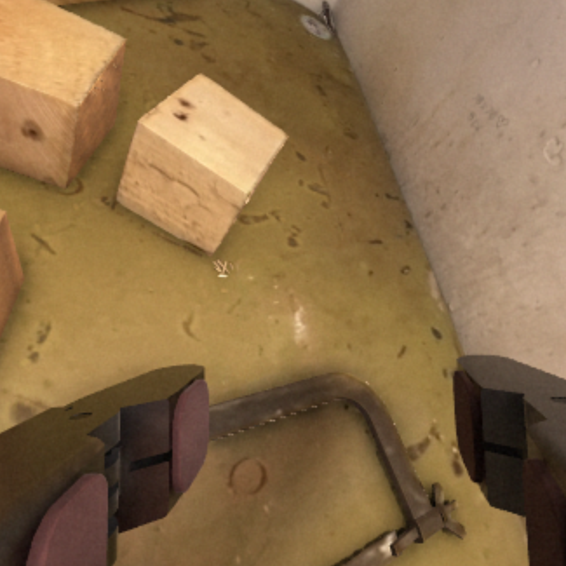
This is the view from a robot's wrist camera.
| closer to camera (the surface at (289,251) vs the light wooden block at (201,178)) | The light wooden block at (201,178). |
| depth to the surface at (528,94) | 29.4 centimeters. |
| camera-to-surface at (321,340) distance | 31.4 centimeters. |
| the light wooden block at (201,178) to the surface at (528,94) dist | 28.8 centimeters. |
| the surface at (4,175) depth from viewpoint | 27.7 centimeters. |
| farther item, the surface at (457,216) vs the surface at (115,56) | The surface at (457,216). |
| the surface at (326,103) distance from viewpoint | 46.6 centimeters. |
